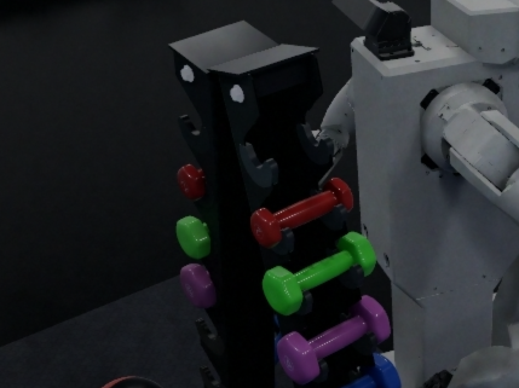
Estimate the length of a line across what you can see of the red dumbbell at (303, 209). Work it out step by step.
Real span: about 14.5 cm
Endpoints: (252, 234), (349, 189)
Apparent span = sqrt((349 - 252)^2 + (234 - 189)^2) = 107 px
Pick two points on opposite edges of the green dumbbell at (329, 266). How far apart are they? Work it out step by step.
Real span: about 16.3 cm
Endpoints: (266, 298), (371, 246)
Apparent span = sqrt((371 - 266)^2 + (298 - 246)^2) = 117 px
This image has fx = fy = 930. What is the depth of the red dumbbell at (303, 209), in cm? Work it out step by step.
Distance from the camera = focal length * real span / apparent span = 930 * 14.5 / 107 = 126.0 cm
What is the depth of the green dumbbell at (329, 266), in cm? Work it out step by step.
Distance from the camera = focal length * real span / apparent span = 930 * 16.3 / 117 = 129.6 cm
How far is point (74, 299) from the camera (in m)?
3.006
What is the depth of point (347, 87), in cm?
196.5
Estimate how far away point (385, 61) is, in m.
1.559
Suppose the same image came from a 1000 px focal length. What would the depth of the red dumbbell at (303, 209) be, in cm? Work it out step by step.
Distance from the camera = focal length * real span / apparent span = 1000 * 14.5 / 107 = 135.5 cm
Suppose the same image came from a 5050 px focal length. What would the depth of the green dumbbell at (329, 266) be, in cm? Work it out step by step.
Distance from the camera = focal length * real span / apparent span = 5050 * 16.3 / 117 = 703.5 cm
